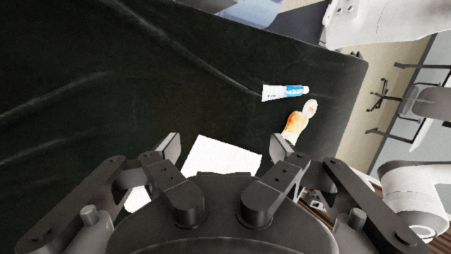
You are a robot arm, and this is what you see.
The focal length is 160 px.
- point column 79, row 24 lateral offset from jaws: left 22.7 cm
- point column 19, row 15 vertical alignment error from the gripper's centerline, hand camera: up 13.2 cm
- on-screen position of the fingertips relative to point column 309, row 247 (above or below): above
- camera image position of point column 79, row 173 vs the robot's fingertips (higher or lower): lower
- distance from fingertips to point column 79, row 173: 33.7 cm
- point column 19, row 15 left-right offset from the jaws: left 27.9 cm
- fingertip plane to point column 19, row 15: 10.9 cm
